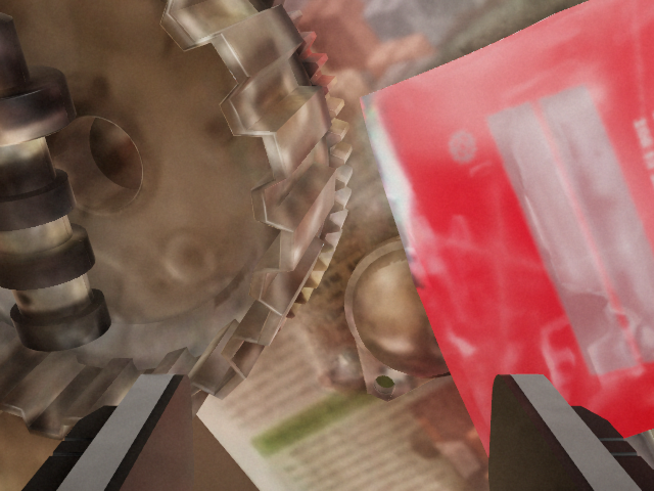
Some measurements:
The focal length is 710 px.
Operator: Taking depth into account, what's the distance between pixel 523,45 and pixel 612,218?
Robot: 4.2 cm
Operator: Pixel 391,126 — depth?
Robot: 16.3 cm
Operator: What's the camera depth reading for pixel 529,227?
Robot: 15.9 cm
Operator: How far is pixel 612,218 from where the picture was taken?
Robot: 15.3 cm
